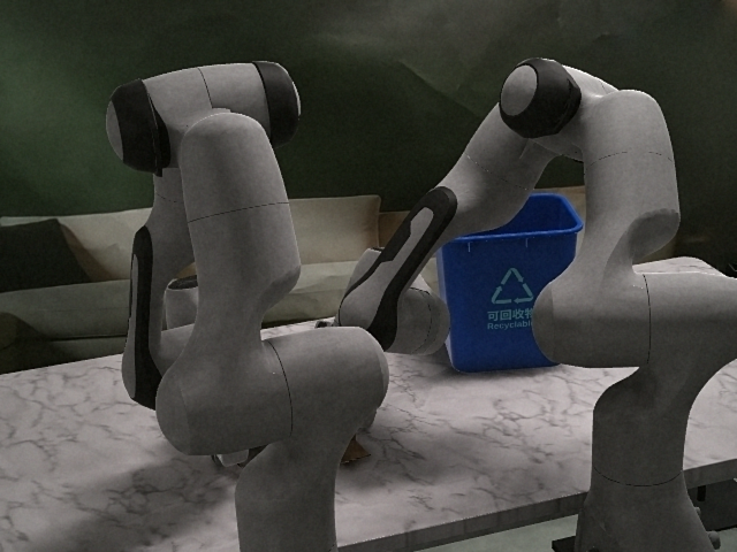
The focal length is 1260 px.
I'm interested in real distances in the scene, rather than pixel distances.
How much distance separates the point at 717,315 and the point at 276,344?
498 millimetres

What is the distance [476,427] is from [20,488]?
0.68 metres

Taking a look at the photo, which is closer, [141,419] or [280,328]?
[141,419]

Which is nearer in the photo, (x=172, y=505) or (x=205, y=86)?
(x=205, y=86)

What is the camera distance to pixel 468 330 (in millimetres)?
2058

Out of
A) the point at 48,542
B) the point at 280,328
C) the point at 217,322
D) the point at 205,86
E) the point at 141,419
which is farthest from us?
the point at 280,328

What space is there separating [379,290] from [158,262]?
329 mm

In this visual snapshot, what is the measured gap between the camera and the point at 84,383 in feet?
6.97

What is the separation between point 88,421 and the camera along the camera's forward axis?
6.573 feet

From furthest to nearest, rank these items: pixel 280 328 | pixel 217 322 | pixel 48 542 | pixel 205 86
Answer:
pixel 280 328 > pixel 48 542 > pixel 205 86 > pixel 217 322

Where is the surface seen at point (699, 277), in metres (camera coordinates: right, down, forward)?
(0.380, 0.002, 1.446)

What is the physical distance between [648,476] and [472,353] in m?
0.61

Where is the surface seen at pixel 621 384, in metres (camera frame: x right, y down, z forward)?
(0.306, 0.132, 1.526)

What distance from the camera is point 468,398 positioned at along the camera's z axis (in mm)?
2016

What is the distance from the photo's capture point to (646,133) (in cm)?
151.4

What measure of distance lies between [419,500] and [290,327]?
2.038 feet

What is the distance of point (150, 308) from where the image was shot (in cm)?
159.0

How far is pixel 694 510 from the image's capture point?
1540 mm

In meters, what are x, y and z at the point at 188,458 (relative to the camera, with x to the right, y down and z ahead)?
(-0.269, 0.273, 1.885)

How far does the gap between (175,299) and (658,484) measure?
2.236ft

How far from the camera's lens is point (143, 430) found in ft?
6.46

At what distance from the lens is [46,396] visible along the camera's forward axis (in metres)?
2.09

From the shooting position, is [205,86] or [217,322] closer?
[217,322]
